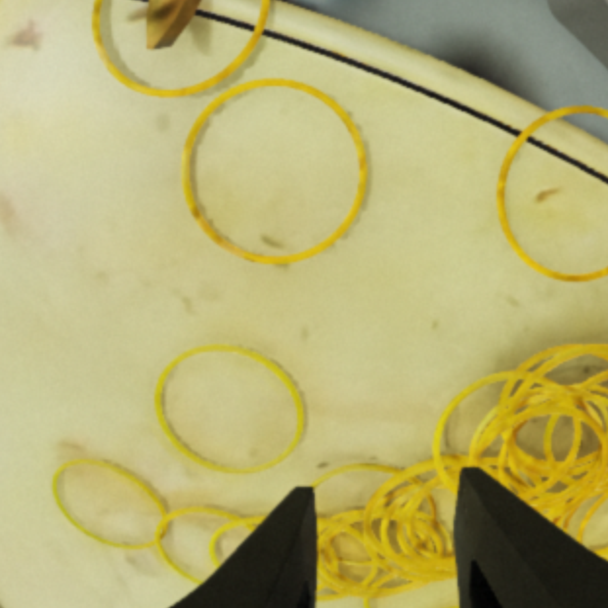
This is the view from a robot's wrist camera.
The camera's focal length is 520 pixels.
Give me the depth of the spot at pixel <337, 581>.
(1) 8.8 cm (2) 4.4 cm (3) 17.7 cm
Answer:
3
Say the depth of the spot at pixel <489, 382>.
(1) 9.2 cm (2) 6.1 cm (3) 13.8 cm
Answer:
3
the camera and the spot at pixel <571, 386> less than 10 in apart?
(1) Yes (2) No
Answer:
1
